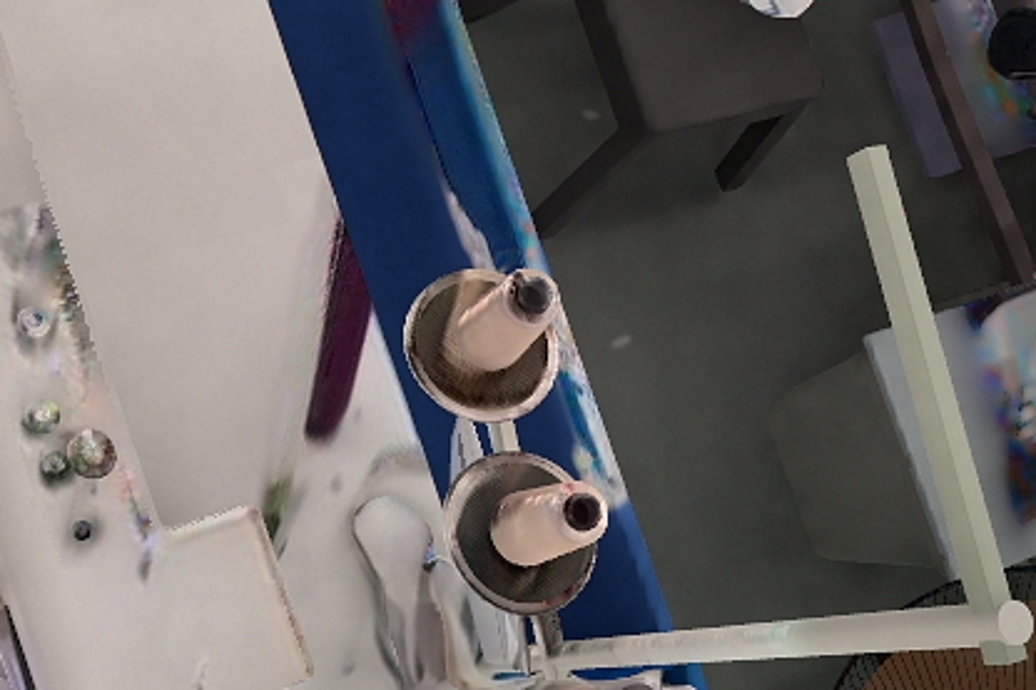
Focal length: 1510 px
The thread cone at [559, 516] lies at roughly 96.8 cm from the camera.
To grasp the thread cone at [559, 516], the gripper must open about 4.7 cm.
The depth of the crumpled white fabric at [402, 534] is 123.4 cm.
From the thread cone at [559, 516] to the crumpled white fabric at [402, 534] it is 29.0 cm.
